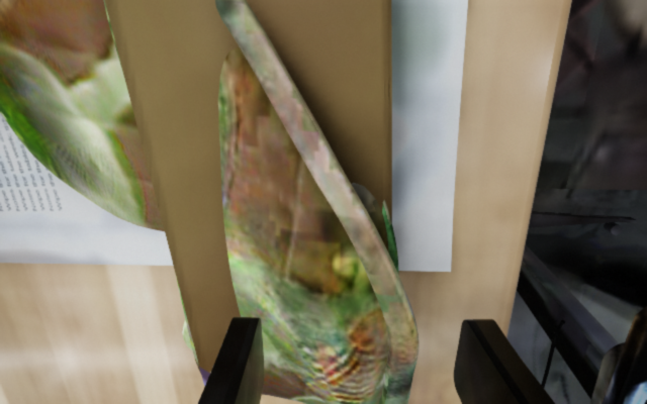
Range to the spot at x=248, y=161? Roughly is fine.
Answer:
about 10 cm
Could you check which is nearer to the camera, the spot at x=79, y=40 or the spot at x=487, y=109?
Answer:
the spot at x=79, y=40
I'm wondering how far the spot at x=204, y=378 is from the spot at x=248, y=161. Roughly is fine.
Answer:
about 8 cm
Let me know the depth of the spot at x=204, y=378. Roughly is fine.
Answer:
about 12 cm
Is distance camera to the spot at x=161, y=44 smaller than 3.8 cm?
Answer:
no
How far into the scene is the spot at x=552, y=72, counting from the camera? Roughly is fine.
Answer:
about 12 cm
